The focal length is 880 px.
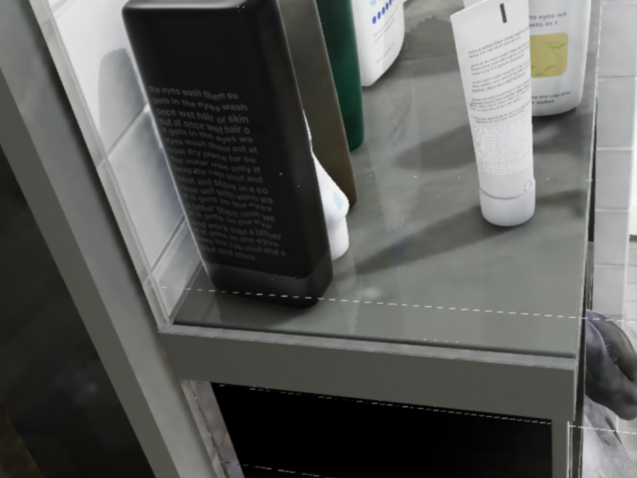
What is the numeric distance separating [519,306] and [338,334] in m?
0.090

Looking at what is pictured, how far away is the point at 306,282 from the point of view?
445 mm

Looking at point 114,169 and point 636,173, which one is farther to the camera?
point 636,173

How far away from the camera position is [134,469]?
1.510 meters

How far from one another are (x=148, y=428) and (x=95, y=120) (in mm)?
191

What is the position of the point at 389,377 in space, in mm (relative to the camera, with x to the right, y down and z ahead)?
(35, 69, 438)

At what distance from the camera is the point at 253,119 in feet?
1.269

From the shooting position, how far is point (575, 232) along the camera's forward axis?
0.471 m

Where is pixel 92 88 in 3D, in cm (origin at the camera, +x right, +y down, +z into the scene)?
(-10.3, -6.8, 39.3)

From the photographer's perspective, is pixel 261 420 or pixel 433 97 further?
pixel 433 97

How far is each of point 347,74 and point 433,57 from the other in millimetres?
140

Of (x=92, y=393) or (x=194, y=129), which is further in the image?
(x=92, y=393)

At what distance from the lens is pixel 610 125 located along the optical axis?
2.721ft

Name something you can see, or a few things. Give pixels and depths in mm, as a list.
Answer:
- black bottle (233, 89): 380 mm
- white tube (484, 36): 417 mm

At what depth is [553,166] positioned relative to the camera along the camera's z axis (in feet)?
1.702

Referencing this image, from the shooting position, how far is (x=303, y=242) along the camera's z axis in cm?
43.2

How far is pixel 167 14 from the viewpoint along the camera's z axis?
372mm

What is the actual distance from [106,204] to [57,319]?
0.912m
